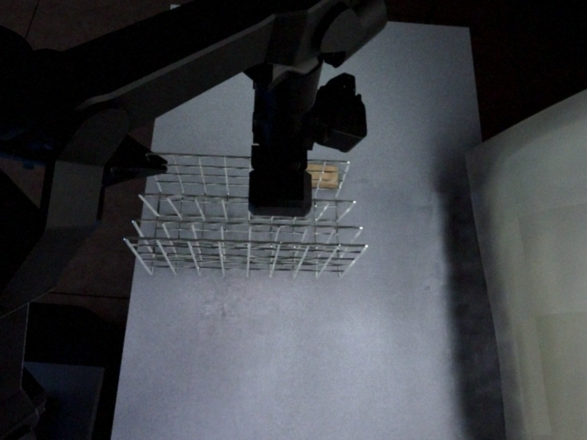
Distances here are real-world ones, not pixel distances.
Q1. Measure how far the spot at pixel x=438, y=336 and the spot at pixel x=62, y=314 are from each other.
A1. 84.7 cm.

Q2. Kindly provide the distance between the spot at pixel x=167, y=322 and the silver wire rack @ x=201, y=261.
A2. 12.1 cm.

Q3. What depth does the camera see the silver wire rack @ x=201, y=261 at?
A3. 52.5 cm.

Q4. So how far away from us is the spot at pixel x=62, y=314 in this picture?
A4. 107.1 cm.

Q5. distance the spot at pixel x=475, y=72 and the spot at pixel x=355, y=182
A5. 134.2 cm.

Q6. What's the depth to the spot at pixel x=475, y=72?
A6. 178.7 cm.

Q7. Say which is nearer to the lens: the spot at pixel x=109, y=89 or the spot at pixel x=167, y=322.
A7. The spot at pixel x=109, y=89.

